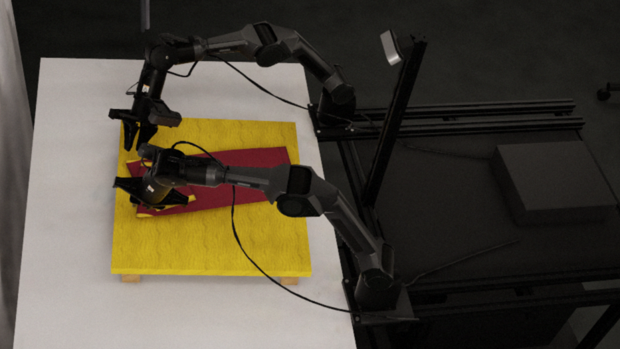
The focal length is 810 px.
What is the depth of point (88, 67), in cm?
225.7
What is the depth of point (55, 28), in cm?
347.9
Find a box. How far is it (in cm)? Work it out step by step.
Position in the image: (574, 195)
Edges: (498, 186), (603, 179)
Span in pixels = sqrt((603 - 498)**2 + (186 - 179)**2) = 105 px
Physical span ~ 27.6 cm
Distance = focal length * physical span / span in pixels = 810 * 27.6 / 105 = 212.9 cm
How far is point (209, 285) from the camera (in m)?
1.870
